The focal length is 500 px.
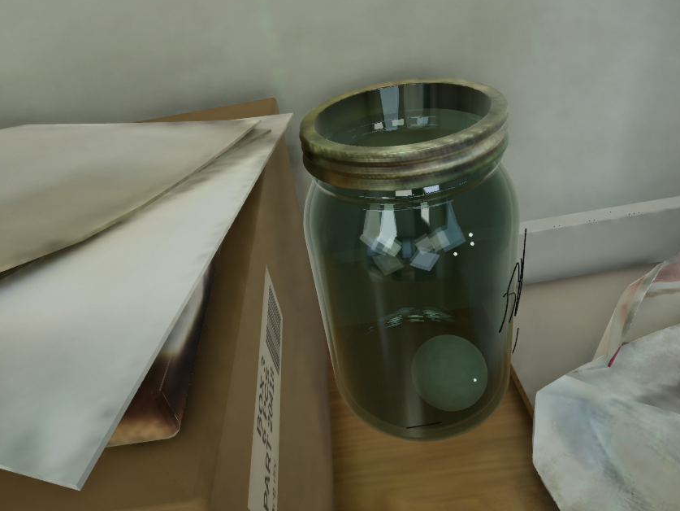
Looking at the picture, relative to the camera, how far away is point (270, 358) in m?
0.140

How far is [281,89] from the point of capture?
0.268 metres

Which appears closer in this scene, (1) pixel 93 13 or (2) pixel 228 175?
(2) pixel 228 175

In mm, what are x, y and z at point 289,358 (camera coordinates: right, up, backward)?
(-18, -36, -175)

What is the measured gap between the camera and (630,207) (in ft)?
1.062

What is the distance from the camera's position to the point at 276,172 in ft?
0.688

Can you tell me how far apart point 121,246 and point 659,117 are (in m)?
0.307

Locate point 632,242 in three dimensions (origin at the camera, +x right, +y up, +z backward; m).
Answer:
(0.186, 0.009, -0.328)

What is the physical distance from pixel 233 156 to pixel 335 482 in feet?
0.590

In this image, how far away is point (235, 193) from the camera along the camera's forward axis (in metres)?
0.127

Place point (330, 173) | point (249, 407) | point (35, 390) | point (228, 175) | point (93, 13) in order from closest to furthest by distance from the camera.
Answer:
point (35, 390), point (249, 407), point (228, 175), point (330, 173), point (93, 13)

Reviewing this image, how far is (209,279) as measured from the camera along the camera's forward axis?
121 millimetres

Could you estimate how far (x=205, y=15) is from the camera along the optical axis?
0.801 ft

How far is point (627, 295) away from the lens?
9.54 inches

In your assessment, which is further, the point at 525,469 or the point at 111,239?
the point at 525,469

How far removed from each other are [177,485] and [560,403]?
19.3 cm

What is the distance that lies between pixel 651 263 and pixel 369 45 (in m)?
0.235
